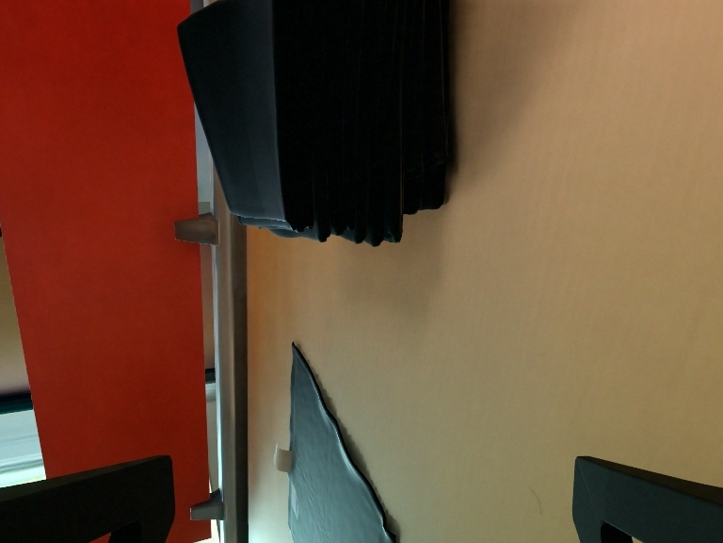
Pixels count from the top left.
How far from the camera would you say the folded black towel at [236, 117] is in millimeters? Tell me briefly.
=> The camera is separated from the folded black towel at [236, 117] by 367 millimeters.
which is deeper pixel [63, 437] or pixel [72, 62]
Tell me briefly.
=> Checking pixel [63, 437] against pixel [72, 62], the farther from the camera turns out to be pixel [63, 437].
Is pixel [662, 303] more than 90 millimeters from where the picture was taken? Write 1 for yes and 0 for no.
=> 1
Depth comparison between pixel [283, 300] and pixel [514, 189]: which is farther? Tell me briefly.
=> Of pixel [283, 300] and pixel [514, 189], the one with the larger depth is pixel [283, 300].
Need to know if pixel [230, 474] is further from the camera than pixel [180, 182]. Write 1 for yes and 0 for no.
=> 1
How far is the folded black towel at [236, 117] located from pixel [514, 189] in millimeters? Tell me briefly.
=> Pixel [514, 189] lies at a distance from the folded black towel at [236, 117] of about 206 millimeters.
